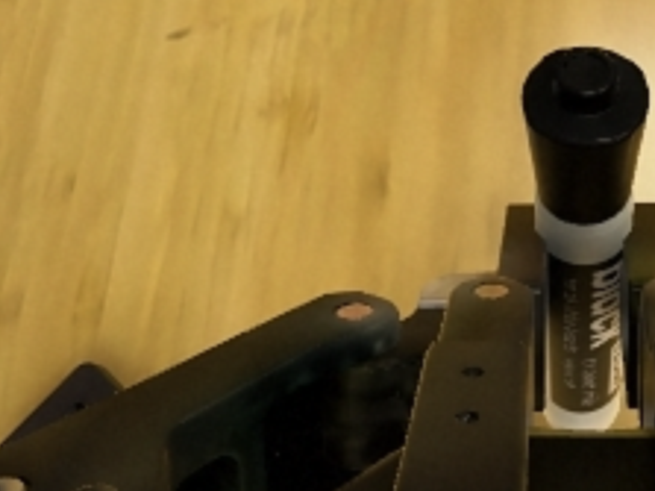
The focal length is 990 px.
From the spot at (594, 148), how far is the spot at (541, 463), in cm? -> ~4.6 centimetres
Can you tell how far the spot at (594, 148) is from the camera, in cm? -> ~13.1 centimetres
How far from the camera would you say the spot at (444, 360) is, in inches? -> ~4.5 inches
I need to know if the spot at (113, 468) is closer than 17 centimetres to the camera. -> Yes
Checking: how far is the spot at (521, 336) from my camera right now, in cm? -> ~12.6 centimetres
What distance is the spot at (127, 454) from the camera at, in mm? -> ~112 millimetres
